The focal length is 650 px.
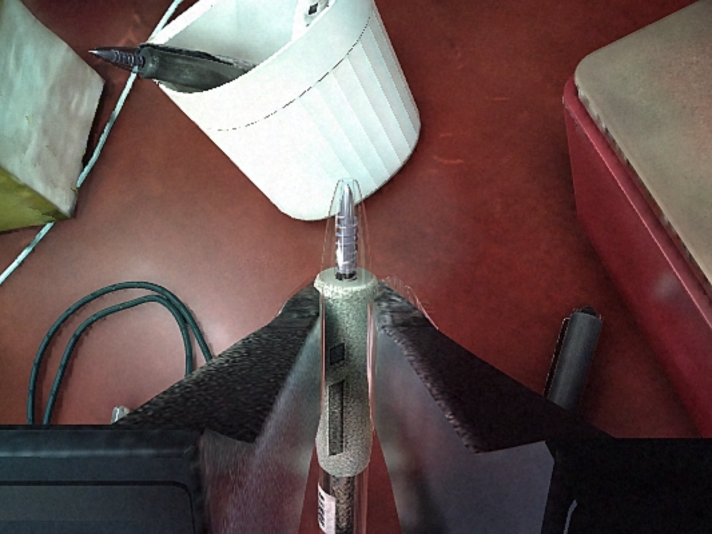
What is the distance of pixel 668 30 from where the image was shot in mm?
181

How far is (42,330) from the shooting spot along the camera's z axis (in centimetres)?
33.9

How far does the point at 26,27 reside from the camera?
34.9 cm

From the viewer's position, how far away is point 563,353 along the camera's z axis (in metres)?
0.232

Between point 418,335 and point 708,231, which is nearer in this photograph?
point 418,335

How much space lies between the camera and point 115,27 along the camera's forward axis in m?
0.429

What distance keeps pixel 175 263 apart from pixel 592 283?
19.5 centimetres

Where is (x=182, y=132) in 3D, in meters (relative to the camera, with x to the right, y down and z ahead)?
(-0.098, -0.076, 0.363)

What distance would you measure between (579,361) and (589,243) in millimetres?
52

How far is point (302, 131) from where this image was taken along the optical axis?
0.247 meters

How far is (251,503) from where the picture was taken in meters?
0.062

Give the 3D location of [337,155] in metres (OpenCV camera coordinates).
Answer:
(-0.008, -0.045, 0.266)

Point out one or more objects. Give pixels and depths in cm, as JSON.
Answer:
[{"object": "dark pointed pen", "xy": [179, 68], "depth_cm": 22.7}, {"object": "red box", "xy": [676, 298], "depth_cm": 17.1}]

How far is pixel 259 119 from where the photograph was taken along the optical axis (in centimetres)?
23.4

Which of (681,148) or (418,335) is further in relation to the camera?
(681,148)

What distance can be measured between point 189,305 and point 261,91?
0.418 ft

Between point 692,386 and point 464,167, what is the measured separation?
13.2cm

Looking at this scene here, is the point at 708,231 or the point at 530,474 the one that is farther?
the point at 708,231
